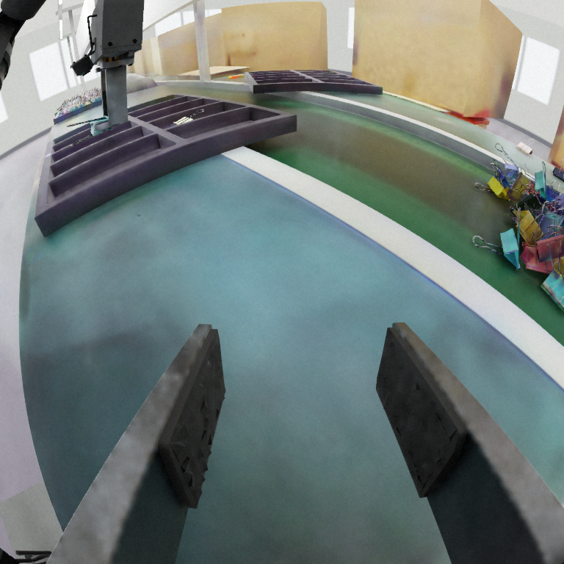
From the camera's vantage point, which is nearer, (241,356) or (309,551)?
(309,551)

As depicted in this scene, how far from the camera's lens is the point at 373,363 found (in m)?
0.151

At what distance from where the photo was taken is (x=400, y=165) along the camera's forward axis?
391 millimetres

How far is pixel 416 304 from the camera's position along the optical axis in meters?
0.179

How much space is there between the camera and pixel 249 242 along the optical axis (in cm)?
22.4

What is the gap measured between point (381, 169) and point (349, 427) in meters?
0.364

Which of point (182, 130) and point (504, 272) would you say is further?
point (182, 130)

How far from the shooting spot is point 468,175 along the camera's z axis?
0.388 m

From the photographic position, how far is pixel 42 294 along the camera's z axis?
0.189 m

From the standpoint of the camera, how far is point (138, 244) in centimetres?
22.9

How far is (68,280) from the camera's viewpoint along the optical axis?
0.201m

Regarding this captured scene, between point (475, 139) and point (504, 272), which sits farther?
point (475, 139)

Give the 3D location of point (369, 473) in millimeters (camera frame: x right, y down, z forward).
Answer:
(42, 92, 110)

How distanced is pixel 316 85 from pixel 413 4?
484 mm

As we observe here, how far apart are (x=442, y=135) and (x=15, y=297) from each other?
6.884 ft

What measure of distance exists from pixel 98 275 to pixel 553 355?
36.9cm

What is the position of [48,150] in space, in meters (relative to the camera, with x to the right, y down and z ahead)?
(-0.535, -0.300, 0.442)
